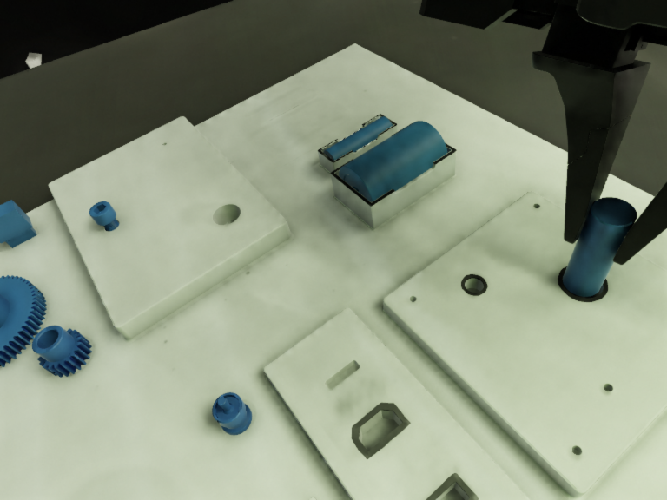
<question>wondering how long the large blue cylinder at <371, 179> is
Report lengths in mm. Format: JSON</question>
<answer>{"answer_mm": 59}</answer>
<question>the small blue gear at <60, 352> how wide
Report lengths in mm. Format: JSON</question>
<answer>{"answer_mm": 26}</answer>
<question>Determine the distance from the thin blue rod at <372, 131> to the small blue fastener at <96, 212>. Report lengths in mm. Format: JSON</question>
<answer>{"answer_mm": 178}</answer>
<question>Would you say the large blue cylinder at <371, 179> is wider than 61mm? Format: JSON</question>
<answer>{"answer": false}</answer>
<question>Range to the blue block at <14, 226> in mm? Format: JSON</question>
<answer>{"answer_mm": 294}</answer>
